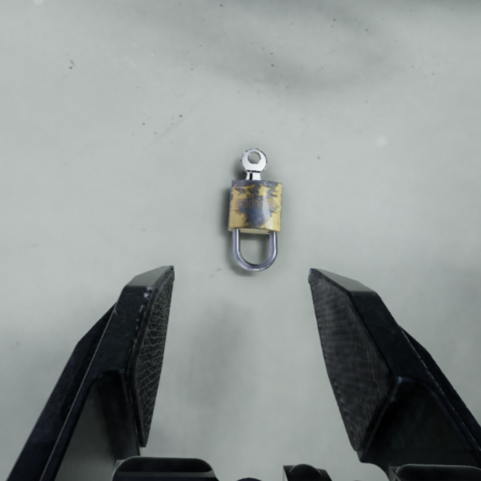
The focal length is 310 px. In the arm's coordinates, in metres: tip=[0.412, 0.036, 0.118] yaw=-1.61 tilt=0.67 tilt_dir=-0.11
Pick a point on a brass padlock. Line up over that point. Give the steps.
Brass padlock: at (260, 197)
Where the gripper would land: (229, 278)
Error right in the picture ≈ 0.013 m
Error up in the picture ≈ 0.038 m
Picture right, in the arm's axes = (cos(yaw), sin(yaw)) = (cos(-1.61), sin(-1.61)) = (-0.039, -0.999)
Picture up, in the arm's axes = (-sin(yaw), cos(yaw)) = (0.999, -0.039)
Move = error right * picture right + error up * picture up = 0.013 * (-0.039, -0.999) + 0.038 * (0.999, -0.039) = (0.037, -0.014) m
Target = tip + move = (0.412, 0.036) + (0.037, -0.014) = (0.449, 0.022) m
Distance to move = sqrt(0.037^2 + (-0.014)^2) = 0.040 m
Lined up before moving (within 0.02 m)? 0.040 >= 0.02, so no
